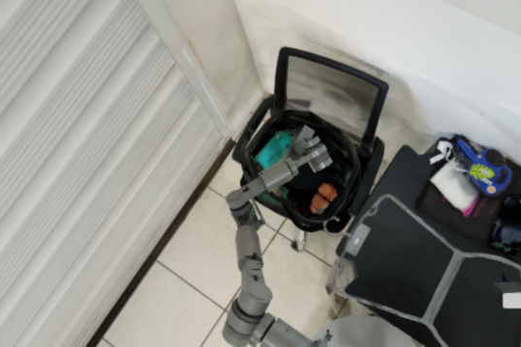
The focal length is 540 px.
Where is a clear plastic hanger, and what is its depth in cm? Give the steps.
Pixel: (360, 235)
Endpoints: (389, 312), (434, 230)
Span in the image = sqrt((434 - 389)^2 + (312 - 230)^2) = 94 px
Actual span: about 32.5 cm
Distance = focal length * actual span / span in the image = 540 * 32.5 / 94 = 186.7 cm
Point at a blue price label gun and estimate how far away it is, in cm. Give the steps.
Pixel: (487, 180)
Endpoints: (467, 171), (501, 153)
Span in the image = sqrt((501 - 467)^2 + (171 - 153)^2) = 38 px
Actual span: about 13.4 cm
Distance = focal length * actual span / span in the image = 540 * 13.4 / 38 = 190.4 cm
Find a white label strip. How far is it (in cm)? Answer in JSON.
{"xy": [443, 146], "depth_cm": 195.8}
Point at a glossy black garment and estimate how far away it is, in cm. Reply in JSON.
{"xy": [517, 234], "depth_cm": 182.8}
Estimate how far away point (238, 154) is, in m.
2.17
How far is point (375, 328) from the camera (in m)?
2.23
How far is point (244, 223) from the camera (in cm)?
171.2
